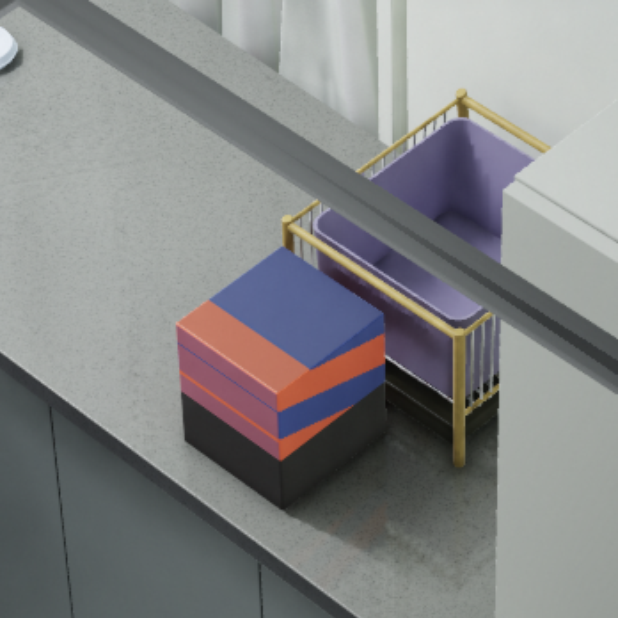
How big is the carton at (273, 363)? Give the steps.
True span ≈ 26.2 cm
Opposite edges: (218, 292), (347, 459)
Apparent span = √((347 - 218)² + (459 - 292)²) = 211 px
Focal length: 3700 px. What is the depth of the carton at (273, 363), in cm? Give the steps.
Depth = focal length · true span / apparent span = 3700 · 26.2 / 211 = 459.4 cm
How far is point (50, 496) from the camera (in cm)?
477.4
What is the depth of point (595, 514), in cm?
371.6
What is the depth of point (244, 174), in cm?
482.8
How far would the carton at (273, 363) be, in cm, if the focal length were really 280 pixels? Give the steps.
Depth = focal length · true span / apparent span = 280 · 26.2 / 211 = 34.8 cm
